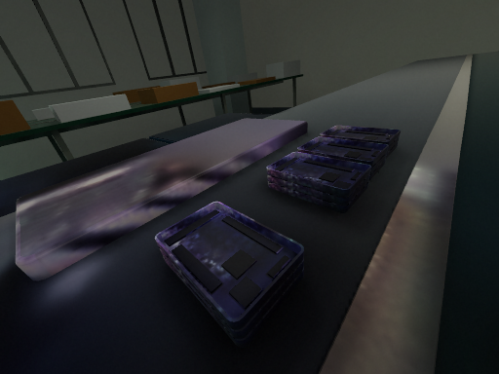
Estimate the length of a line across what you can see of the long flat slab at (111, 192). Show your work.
Physical size ≈ 46.4 cm
Edges: (15, 247), (248, 117)
Apparent size = √((248 - 15)² + (247 - 117)²) = 267 px
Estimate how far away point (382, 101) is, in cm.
63.4
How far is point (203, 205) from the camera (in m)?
0.245
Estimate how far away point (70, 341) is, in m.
0.128
